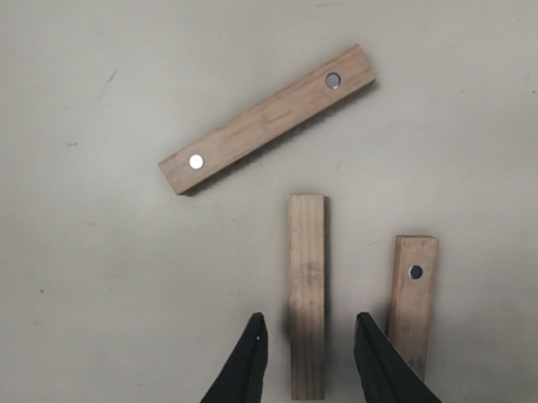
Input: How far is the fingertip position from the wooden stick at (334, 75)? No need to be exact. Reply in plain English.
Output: Distance is 12 centimeters.
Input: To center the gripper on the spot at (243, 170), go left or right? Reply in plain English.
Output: Confirmed: left.
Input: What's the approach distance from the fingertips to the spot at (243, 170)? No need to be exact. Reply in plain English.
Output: That'd be 4 centimeters.
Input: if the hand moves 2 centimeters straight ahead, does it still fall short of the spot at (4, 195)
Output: yes
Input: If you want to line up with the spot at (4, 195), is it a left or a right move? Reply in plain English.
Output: Easy: left.
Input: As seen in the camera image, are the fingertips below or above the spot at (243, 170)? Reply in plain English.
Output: In the camera image, the fingertips are below the spot at (243, 170).
